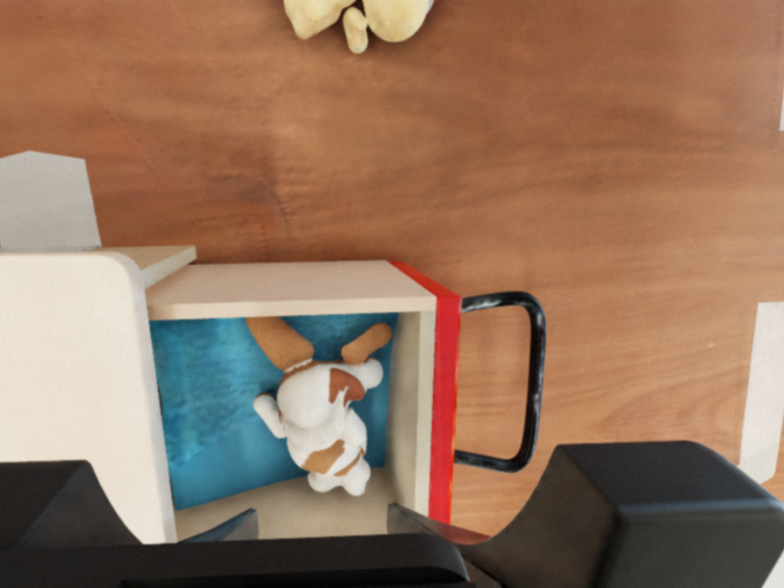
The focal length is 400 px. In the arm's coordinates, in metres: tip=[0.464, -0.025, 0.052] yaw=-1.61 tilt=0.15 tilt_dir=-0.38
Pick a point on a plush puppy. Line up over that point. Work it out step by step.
Plush puppy: pixel (312, 444)
Going straight down, the gripper lands at: (318, 463)
Gap right in the image ~ -0.003 m
Gap up in the image ~ 0.014 m
Image right, in the arm's axes = (cos(yaw), sin(yaw)) = (cos(-1.61), sin(-1.61)) = (-0.039, -0.999)
Image up, in the arm's axes = (-sin(yaw), cos(yaw)) = (0.999, -0.039)
Move = gap right * image right + gap up * image up = -0.003 * (-0.039, -0.999) + 0.014 * (0.999, -0.039) = (0.014, 0.002) m
Goal = tip + move = (0.464, -0.025) + (0.014, 0.002) = (0.478, -0.023) m
Distance to move = sqrt(0.014**2 + 0.002**2) = 0.014 m
Lined up to begin with (within 0.02 m)? 0.014 < 0.02, so yes
